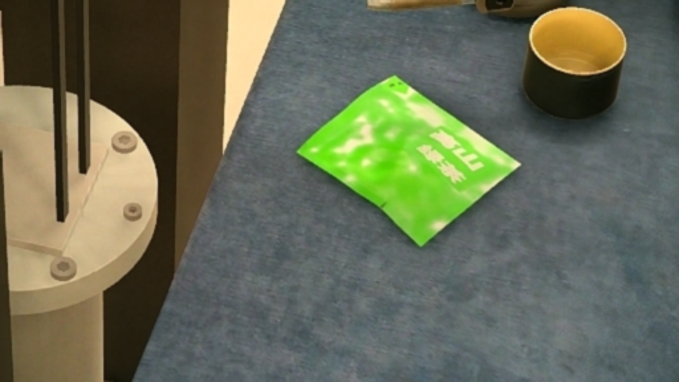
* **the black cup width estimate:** 0.06 meters
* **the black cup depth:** 1.47 meters
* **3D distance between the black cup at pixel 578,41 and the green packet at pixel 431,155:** 0.13 meters
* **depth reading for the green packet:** 1.41 meters
